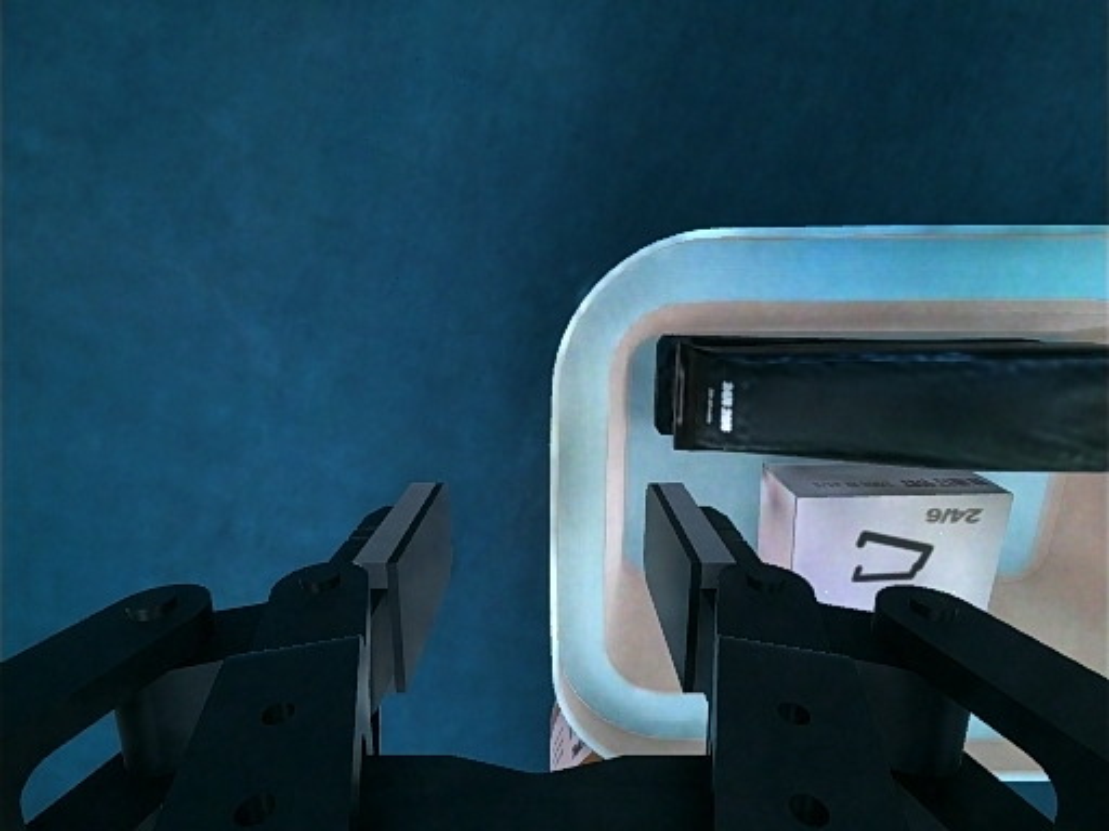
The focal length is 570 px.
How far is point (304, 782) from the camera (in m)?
0.04
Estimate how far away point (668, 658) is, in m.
0.16
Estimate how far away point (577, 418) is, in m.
0.13
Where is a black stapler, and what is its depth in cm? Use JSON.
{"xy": [932, 405], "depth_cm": 13.0}
